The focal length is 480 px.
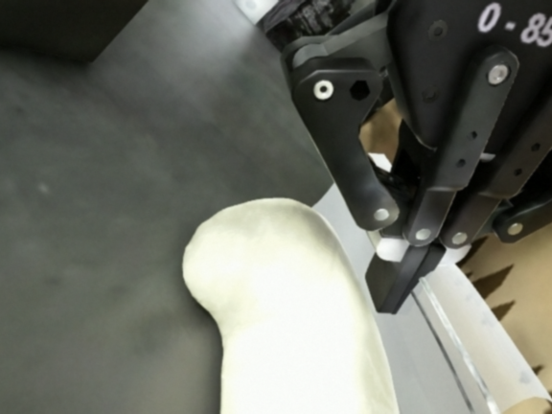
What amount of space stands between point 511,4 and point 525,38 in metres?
0.011

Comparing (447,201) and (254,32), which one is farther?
(254,32)

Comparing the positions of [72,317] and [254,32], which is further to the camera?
[254,32]

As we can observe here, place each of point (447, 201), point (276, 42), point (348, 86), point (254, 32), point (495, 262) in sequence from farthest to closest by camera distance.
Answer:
point (276, 42) → point (254, 32) → point (495, 262) → point (447, 201) → point (348, 86)

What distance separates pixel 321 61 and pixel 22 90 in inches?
4.51

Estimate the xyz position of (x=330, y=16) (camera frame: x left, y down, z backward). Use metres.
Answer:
(-0.071, -0.247, -0.622)

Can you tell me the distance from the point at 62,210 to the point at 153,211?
42 mm

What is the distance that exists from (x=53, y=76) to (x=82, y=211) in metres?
0.069

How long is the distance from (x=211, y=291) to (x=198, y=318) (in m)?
0.012

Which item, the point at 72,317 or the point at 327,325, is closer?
the point at 72,317

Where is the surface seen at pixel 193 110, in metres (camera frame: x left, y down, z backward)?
(0.049, -0.057, -0.286)

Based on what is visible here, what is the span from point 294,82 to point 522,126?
0.068 meters

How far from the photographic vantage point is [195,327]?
0.551 ft

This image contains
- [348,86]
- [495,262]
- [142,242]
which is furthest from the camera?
[495,262]

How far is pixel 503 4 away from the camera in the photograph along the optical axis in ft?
0.380

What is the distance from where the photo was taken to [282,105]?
46.9cm

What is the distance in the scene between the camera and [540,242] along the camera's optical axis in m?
0.184

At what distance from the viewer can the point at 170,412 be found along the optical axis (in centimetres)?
13.7

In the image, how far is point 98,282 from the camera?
14.6cm

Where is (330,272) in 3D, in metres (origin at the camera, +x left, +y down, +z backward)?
(-0.020, 0.025, -0.180)

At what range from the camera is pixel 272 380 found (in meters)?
0.143

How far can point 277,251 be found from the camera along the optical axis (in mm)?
175

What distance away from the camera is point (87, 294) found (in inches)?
5.53
